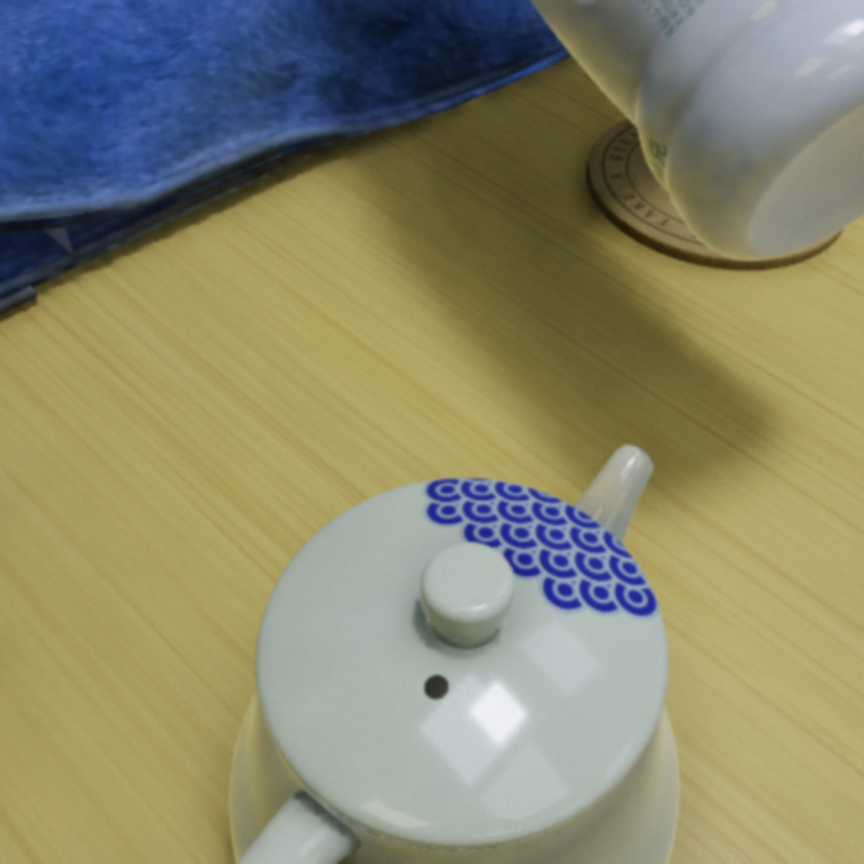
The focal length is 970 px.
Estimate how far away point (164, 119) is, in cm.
32.8
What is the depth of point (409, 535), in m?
0.157
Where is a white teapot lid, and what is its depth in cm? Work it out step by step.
Location: (459, 614)
Edges: (256, 663), (667, 663)
Size in the image = 667 - 256 = 411 px
Physical size ≈ 6.2 cm
Distance from the camera = focal length × physical size / size in the image = 970 × 6.2 / 411 = 14.6 cm
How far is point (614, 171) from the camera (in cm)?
35.4
